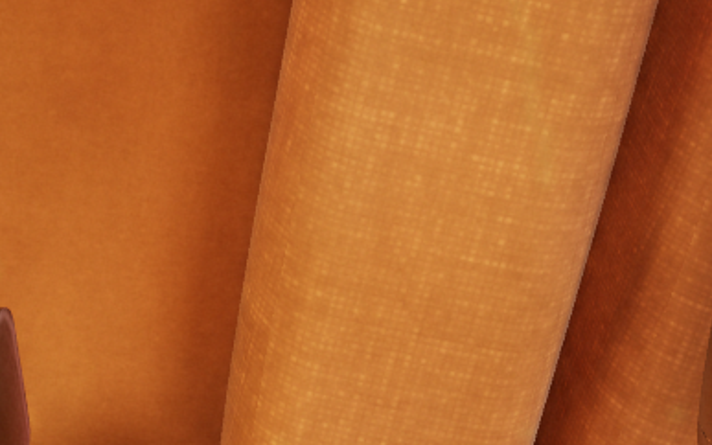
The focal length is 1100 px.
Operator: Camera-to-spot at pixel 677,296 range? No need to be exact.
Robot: 28cm
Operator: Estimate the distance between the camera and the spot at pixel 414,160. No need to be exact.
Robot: 26cm
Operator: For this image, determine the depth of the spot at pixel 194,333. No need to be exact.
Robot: 52cm
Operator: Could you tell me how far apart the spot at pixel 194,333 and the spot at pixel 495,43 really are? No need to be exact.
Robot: 30cm
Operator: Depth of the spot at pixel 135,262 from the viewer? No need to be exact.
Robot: 49cm
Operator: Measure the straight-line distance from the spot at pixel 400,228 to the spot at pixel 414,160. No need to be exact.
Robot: 2cm
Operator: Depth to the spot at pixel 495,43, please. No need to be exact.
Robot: 25cm
